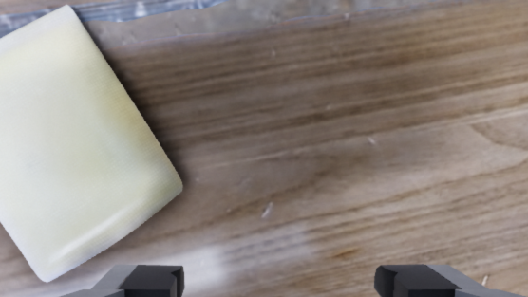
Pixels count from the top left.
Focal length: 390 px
What advance is still needed to bring the fingertips level with the pale yellow sponge? Answer: About 88 mm
Say the move that gets the fingers lined up with the pale yellow sponge. Answer: Left 95 mm, up 44 mm
How far is the fingertip position from the spot at <193, 193>? Answer: About 114 mm
